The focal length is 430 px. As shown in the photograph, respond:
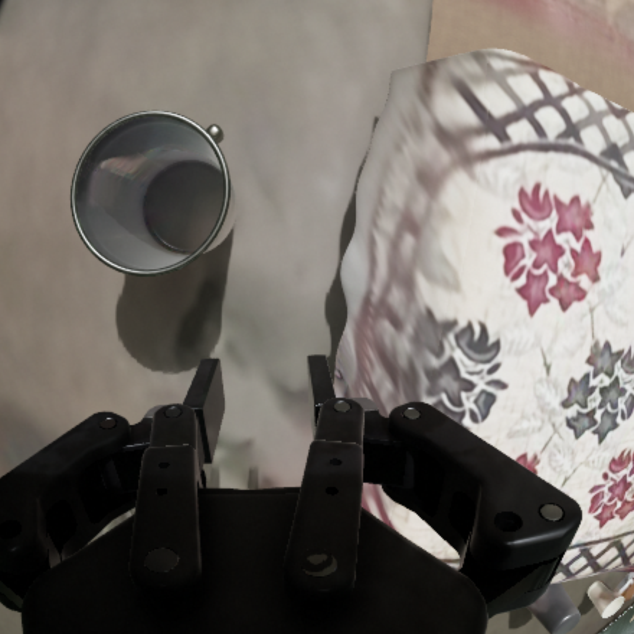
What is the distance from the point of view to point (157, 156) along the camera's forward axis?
332mm

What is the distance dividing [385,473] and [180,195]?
0.350 metres

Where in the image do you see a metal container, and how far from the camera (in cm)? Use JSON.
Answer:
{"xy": [163, 213], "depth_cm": 38.9}

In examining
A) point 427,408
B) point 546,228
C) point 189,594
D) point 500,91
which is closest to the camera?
point 189,594

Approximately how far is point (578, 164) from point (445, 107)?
4.37 inches

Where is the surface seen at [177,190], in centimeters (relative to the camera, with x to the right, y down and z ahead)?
(-13.2, -12.0, 38.6)

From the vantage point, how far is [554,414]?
0.311m

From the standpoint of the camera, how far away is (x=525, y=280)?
281 millimetres

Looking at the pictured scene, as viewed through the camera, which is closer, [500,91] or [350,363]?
[500,91]

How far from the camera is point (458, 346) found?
28.6 centimetres

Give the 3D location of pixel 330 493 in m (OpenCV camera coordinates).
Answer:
(0.003, 0.034, 0.080)

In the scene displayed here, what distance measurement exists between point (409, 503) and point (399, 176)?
0.879 feet

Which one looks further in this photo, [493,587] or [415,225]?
[415,225]

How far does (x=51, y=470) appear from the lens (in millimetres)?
85

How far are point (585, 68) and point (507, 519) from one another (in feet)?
1.825

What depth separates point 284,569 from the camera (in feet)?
0.201

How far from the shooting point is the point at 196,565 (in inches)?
2.40

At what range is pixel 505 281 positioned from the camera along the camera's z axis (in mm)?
278

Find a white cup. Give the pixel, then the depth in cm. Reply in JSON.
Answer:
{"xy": [601, 592], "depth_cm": 54.8}
